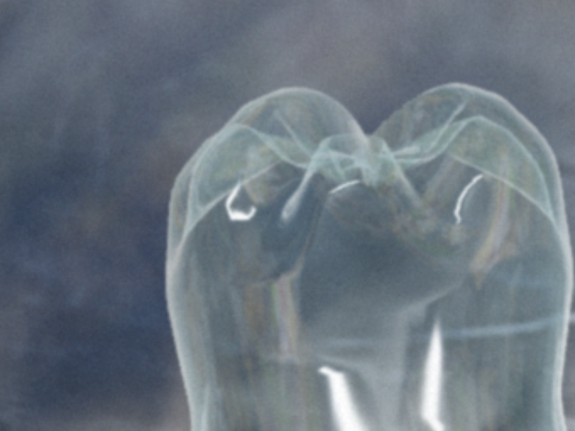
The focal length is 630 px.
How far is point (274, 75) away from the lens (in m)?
0.124

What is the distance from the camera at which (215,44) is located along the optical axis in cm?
12.6

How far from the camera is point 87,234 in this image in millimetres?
128

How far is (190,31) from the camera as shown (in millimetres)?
127

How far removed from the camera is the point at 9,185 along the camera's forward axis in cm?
13.1

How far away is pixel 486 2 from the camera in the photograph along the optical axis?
119mm

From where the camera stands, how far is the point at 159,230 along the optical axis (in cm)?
12.5

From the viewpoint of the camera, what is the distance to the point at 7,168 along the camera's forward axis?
0.131m

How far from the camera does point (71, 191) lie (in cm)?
12.9
